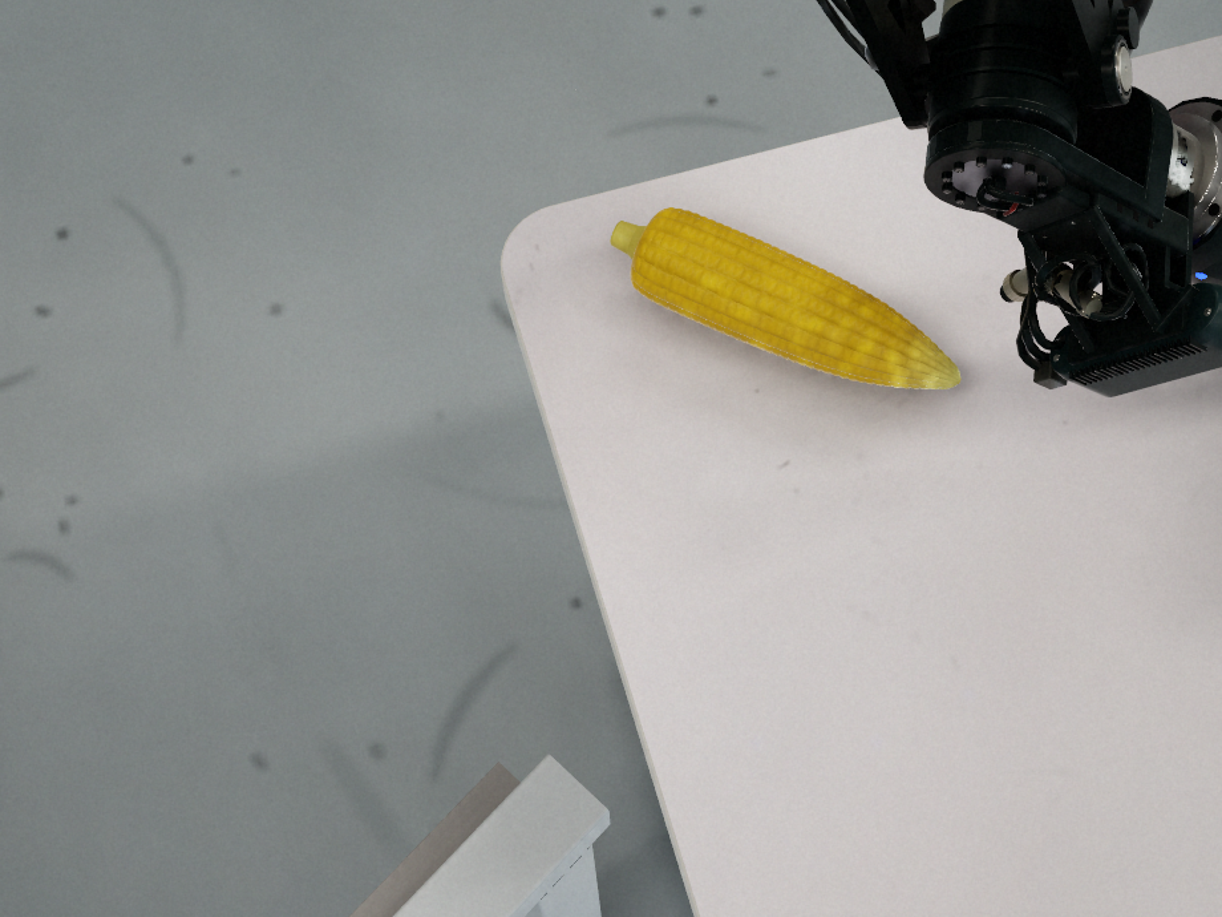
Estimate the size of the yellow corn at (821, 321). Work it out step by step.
Actual size ≈ 19.5 cm
Edge pixels: (613, 231), (960, 381)
Apparent size = √((960 − 613)² + (381 − 231)²) = 378 px
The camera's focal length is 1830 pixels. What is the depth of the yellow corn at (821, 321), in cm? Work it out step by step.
Distance from the camera = focal length × actual size ÷ apparent size = 1830 × 19.5 ÷ 378 = 94.4 cm
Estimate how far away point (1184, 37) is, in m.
1.95
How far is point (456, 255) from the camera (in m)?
1.83
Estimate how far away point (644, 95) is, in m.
1.91
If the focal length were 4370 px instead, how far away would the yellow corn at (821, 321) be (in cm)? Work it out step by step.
Distance from the camera = focal length × actual size ÷ apparent size = 4370 × 19.5 ÷ 378 = 225.4 cm
